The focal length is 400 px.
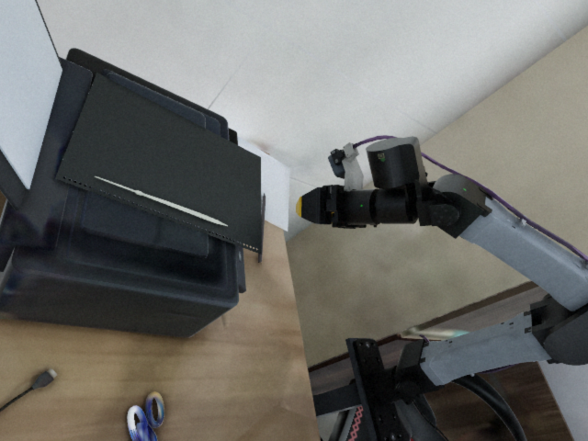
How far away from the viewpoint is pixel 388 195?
24.05 inches

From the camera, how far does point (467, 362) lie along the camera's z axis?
677mm

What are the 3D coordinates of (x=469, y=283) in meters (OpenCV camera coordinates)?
(0.394, 0.141, 0.925)

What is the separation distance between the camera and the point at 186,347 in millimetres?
622

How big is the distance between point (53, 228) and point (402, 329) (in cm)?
83.8

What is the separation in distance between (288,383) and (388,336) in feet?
1.41

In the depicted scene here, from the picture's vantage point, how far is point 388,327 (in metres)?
1.06

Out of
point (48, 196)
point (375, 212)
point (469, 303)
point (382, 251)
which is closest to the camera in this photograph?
point (48, 196)

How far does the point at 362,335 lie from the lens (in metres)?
1.11

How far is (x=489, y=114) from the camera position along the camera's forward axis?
3.256ft

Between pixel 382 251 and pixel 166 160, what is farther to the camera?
pixel 382 251

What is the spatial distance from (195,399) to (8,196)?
1.228 feet

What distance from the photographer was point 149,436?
518mm

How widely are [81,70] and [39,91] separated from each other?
0.387ft

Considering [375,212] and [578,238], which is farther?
[578,238]

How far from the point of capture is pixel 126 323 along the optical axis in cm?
54.7

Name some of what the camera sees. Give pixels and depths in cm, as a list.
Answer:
- scissors [144, 435]: 51.7 cm
- black printer [158, 277]: 49.6 cm
- black folder cover [175, 169]: 59.2 cm
- long thin white strip [186, 210]: 56.4 cm
- black usb cable [48, 374]: 47.9 cm

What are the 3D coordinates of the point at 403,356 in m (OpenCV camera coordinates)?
(0.204, 0.252, 0.762)
